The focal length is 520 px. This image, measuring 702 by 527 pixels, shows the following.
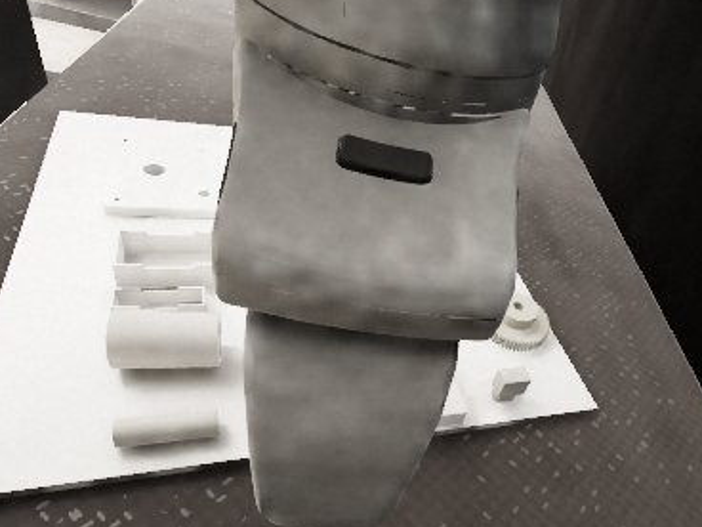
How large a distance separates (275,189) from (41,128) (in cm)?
50.1

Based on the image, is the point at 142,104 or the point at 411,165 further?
the point at 142,104

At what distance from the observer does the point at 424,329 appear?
110 mm

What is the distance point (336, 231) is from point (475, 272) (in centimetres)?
3.0

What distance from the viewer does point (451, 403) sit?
32.3 cm

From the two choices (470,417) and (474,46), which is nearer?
(474,46)

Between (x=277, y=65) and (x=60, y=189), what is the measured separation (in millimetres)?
385

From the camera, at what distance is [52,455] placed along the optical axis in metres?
0.287

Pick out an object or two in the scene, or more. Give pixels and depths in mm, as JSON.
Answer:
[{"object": "slender grey cylinder", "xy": [170, 428], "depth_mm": 290}, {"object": "cart", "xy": [86, 6], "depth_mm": 1674}, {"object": "thick grey cylinder", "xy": [128, 346], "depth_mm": 314}]

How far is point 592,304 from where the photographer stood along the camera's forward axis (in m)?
0.454

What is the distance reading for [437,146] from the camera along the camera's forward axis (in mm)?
124

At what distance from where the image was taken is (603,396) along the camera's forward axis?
36.8cm

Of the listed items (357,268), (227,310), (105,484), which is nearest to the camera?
(357,268)

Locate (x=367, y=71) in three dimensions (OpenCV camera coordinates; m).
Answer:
(0.005, -0.042, 0.123)

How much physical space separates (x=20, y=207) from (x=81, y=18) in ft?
4.323

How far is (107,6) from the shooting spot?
170.7 centimetres

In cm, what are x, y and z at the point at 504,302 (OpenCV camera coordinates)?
(3.3, 0.9, 10.6)

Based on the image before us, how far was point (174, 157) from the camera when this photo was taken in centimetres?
50.6
